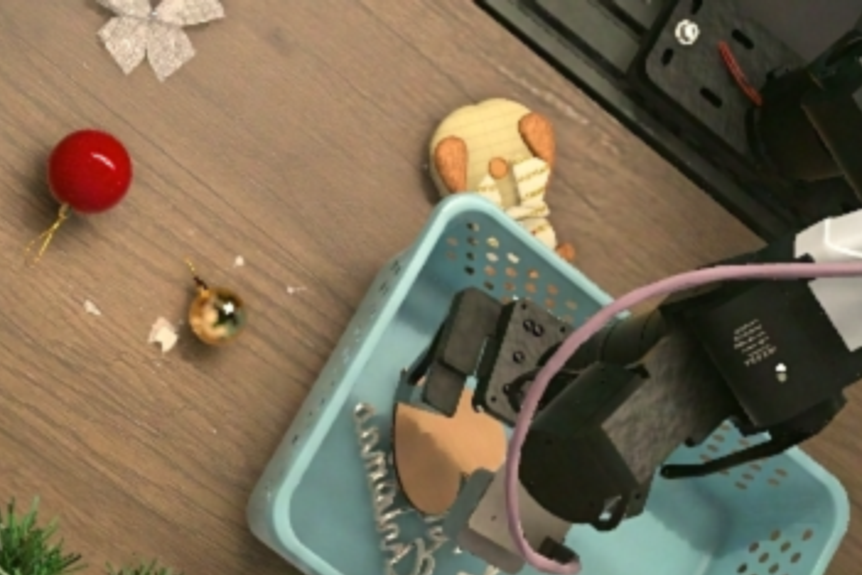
Is the small gold ball ornament at (219, 313) more than 0.2 ft wide, edge to edge? (Y/N)
N.
How far does the small gold ball ornament at (219, 313) lie from the point of view of this shot?
7.4 ft.
Let me know the depth of the white bow ornament at (165, 28).
7.5 ft.
How much distance lies between the white lettering ornament at (426, 554) and the small gold ball ornament at (219, 313), point to point?
0.6 ft.
